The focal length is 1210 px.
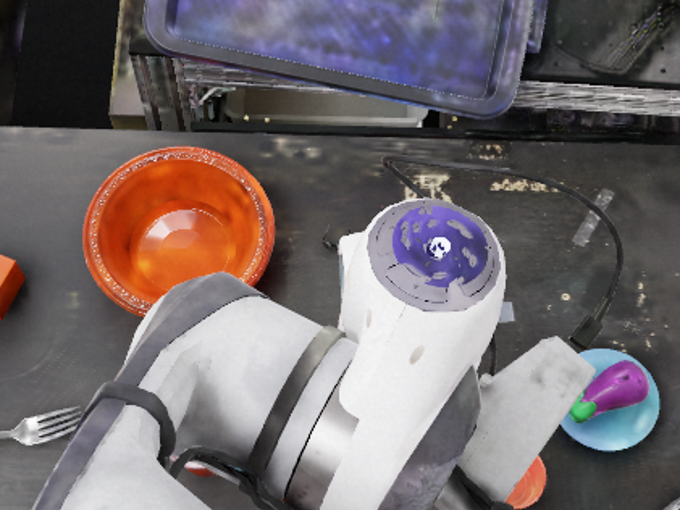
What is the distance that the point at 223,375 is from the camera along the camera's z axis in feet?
2.006

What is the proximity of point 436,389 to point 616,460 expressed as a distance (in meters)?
0.550

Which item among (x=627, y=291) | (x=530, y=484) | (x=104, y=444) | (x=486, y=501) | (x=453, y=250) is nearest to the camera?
(x=104, y=444)

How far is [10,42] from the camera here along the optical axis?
2.133 metres

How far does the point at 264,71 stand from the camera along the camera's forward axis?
112.2 cm

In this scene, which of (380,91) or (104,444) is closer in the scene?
(104,444)

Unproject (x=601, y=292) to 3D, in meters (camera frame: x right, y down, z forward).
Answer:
(0.253, 0.037, 1.171)

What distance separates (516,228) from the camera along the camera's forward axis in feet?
3.921

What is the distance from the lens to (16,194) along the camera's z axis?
119.9 cm

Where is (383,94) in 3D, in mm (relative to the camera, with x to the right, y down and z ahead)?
(41, -150, 1133)

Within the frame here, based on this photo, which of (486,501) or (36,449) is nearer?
(486,501)

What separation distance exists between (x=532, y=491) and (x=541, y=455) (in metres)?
0.040

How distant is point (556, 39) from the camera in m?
1.191

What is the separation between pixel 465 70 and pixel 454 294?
59.7cm

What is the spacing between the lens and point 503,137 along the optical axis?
1.287 m

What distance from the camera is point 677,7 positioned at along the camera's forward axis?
3.966ft

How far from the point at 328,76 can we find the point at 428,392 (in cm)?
57.2
